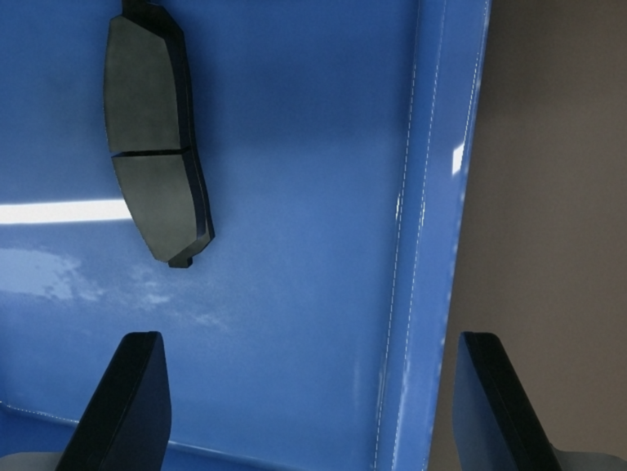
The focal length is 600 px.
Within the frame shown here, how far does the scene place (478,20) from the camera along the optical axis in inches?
7.37

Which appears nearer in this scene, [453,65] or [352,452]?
[453,65]

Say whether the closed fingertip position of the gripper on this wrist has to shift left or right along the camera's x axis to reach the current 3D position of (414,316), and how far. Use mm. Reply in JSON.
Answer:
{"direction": "right", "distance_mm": 39}

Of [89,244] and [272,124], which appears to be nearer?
[272,124]

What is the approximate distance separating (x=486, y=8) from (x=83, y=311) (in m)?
0.234

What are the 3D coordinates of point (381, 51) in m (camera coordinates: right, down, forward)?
(0.026, -0.069, 0.226)

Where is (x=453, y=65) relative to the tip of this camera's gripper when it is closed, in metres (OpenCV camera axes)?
(0.045, -0.079, 0.080)

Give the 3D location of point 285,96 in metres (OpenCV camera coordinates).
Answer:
(-0.011, -0.055, 0.242)

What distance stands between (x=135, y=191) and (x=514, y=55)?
6.30 inches

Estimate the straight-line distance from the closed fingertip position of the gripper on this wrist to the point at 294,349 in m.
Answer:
0.172

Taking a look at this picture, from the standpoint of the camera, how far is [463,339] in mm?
104

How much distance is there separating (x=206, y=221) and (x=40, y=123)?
8.9 cm

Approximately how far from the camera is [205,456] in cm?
31.7

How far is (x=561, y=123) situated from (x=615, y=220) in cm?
4.3

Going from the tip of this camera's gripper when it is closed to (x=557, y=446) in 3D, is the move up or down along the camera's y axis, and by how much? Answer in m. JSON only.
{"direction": "down", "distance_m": 0.070}

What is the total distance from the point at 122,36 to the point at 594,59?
17.5 centimetres

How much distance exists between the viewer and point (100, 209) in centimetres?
28.2

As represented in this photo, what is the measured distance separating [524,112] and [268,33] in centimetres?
10.2

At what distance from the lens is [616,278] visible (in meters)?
0.238

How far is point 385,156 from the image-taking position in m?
0.240

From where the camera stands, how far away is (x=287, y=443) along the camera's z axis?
30.3 cm

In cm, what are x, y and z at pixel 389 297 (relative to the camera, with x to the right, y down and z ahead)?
(3.3, 2.7, 26.1)

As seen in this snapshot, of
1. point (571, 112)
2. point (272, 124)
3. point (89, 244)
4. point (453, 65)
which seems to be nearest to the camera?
point (453, 65)

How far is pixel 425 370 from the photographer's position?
0.235 meters

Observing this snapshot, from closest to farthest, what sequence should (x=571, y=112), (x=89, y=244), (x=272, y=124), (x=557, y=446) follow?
(x=571, y=112) < (x=272, y=124) < (x=557, y=446) < (x=89, y=244)

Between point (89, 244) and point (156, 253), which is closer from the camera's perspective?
point (156, 253)

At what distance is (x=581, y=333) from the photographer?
0.249 m
